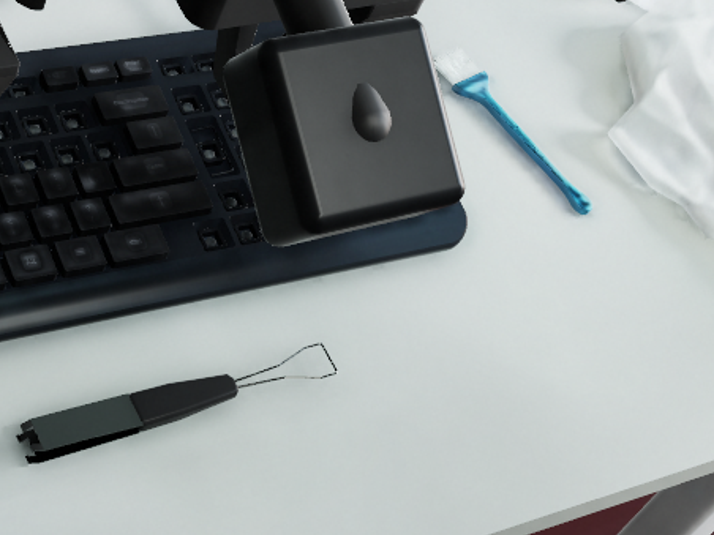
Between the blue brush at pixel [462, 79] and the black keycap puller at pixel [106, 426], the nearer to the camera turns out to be the black keycap puller.
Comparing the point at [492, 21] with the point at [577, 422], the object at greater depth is the point at [492, 21].
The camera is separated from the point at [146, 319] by 82.0 cm.
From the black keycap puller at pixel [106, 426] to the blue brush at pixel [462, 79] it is 31.4 cm.
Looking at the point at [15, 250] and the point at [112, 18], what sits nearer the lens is the point at [15, 250].
